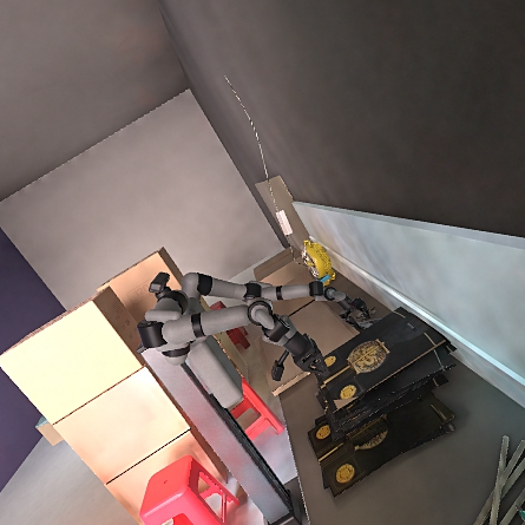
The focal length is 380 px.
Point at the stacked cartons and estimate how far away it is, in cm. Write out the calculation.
Pixel: (61, 374)
Opposite edges: (52, 319), (100, 395)
Size in the image = √((100 − 52)² + (395 − 319)²) = 90 px
Real size ≈ 49.3 cm
Depth = focal length × real size / size in the image = 380 × 49.3 / 90 = 208.2 cm
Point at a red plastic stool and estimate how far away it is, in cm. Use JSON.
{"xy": [186, 503], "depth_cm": 183.2}
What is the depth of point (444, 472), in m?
0.88
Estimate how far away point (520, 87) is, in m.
0.46
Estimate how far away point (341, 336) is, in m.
1.60
